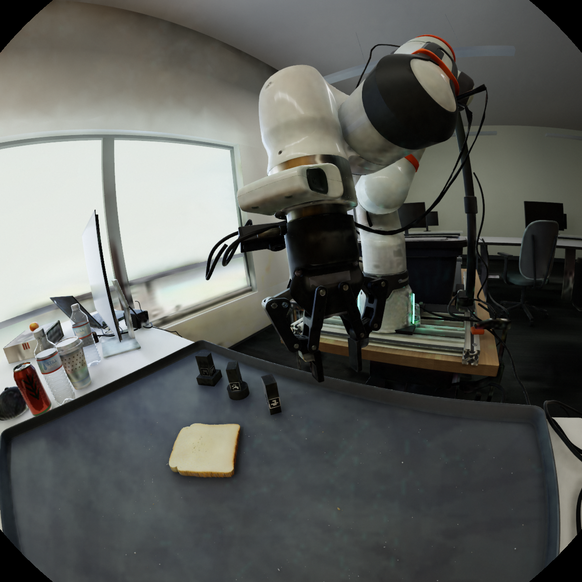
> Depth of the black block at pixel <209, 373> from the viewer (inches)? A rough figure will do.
20 inches.
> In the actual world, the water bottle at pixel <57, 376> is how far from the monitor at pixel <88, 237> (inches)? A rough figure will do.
17 inches.
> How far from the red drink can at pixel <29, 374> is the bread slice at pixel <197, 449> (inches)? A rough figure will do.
18 inches.
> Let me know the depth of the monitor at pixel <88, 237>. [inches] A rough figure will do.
24 inches.
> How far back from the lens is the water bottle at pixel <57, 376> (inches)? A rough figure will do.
15 inches.
